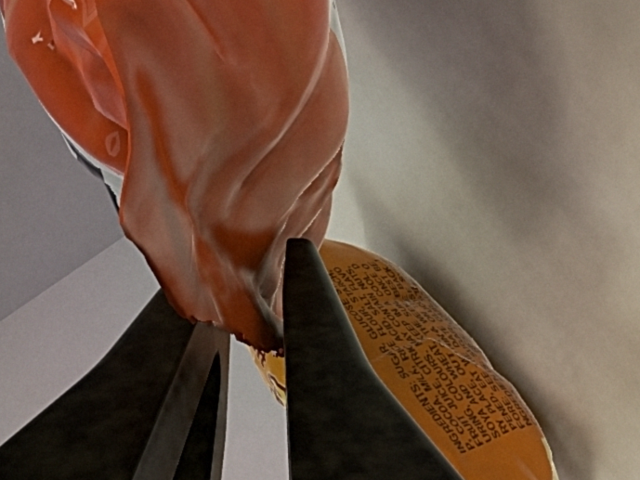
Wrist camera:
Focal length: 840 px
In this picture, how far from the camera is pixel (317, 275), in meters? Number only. 0.095
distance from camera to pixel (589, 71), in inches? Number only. 5.4
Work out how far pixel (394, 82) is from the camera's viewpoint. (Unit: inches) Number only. 8.8
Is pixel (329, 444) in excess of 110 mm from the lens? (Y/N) N
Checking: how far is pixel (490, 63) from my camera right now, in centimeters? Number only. 16.6
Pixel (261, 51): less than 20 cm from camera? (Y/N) Y
